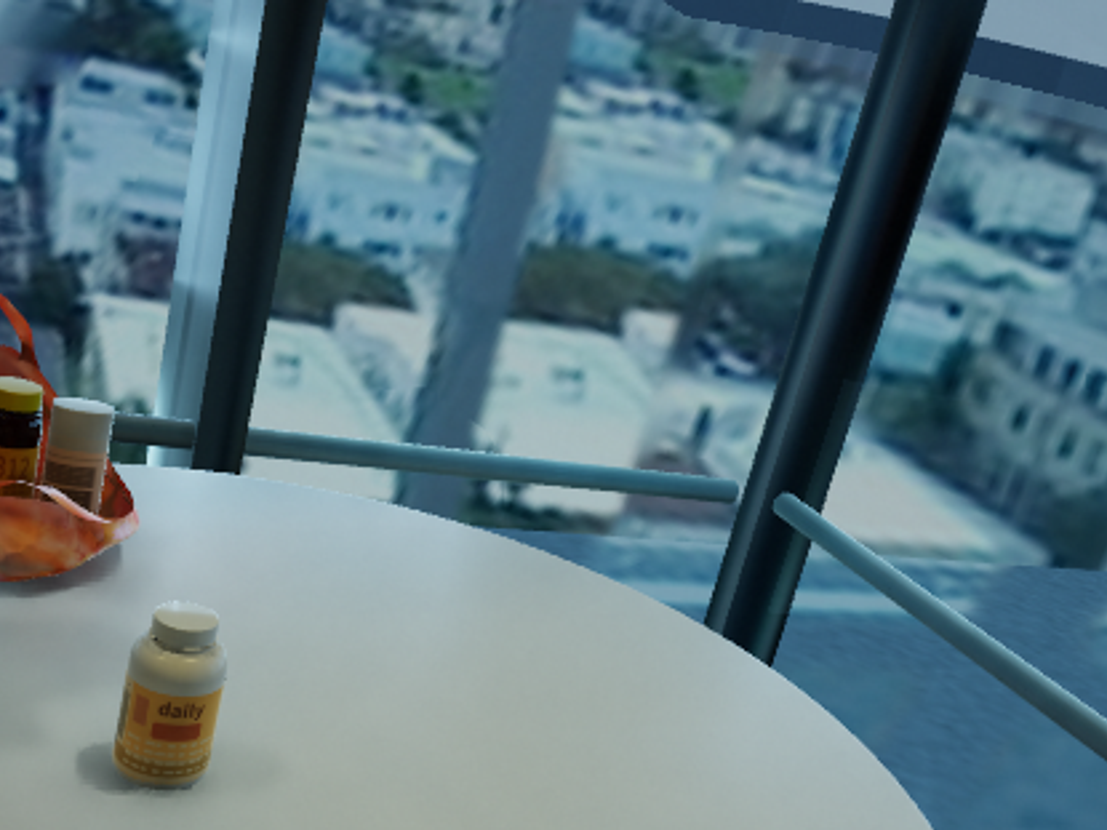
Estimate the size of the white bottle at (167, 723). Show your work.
Physical span: about 8.6 cm
Endpoints: (156, 789), (181, 646)
Span in the image = sqrt((181 - 156)^2 + (789 - 646)^2) = 145 px
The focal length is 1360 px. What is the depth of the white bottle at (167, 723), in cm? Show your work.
Depth = focal length * physical span / span in the image = 1360 * 8.6 / 145 = 80.7 cm
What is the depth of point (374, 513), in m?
1.292
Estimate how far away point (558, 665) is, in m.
1.074
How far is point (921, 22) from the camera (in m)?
2.051
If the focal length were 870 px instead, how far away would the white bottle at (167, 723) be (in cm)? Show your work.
Depth = focal length * physical span / span in the image = 870 * 8.6 / 145 = 51.6 cm
